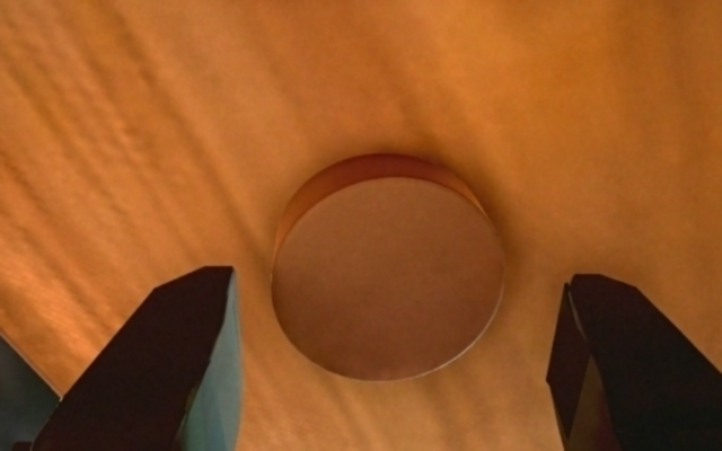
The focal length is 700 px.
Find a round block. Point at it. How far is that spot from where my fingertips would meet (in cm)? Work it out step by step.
Where the fingertips would meet: pixel (396, 309), depth ≈ 11.8 cm
Round block: pixel (357, 283), depth ≈ 11.9 cm
Ahead = object depth - fingertip depth = 11.9 - 11.8 = 0.1 cm
Right of the fingertips ≈ -0.7 cm
Down from the fingertips ≈ -0.4 cm
Distance = √(ahead² + right² + down²) = √(0.1² + (-0.7)² + (-0.4)²) = 0.8 cm
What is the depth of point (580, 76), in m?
0.117
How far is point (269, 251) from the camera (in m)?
0.135
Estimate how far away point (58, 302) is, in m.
0.141
